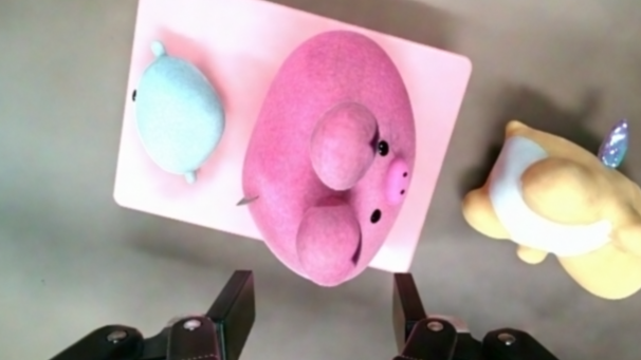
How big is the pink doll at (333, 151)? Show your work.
True size ≈ 17.1 cm
Edge pixels: (287, 266), (377, 42)
Size in pixels = √((377 − 287)² + (266 − 42)²) = 241 px
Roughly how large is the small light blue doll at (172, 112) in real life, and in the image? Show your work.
True size ≈ 8.2 cm
Edge pixels: (148, 154), (199, 69)
Size in pixels = √((199 − 148)² + (154 − 69)²) = 99 px
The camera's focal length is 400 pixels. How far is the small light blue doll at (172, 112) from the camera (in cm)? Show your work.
Distance = focal length × true size / size in pixels = 400 × 8.2 / 99 = 33.1 cm
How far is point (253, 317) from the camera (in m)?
0.157
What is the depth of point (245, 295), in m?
0.146
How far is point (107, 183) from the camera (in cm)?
49.4
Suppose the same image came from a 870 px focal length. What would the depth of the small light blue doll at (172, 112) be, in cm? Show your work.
Distance = focal length × true size / size in pixels = 870 × 8.2 / 99 = 72.1 cm
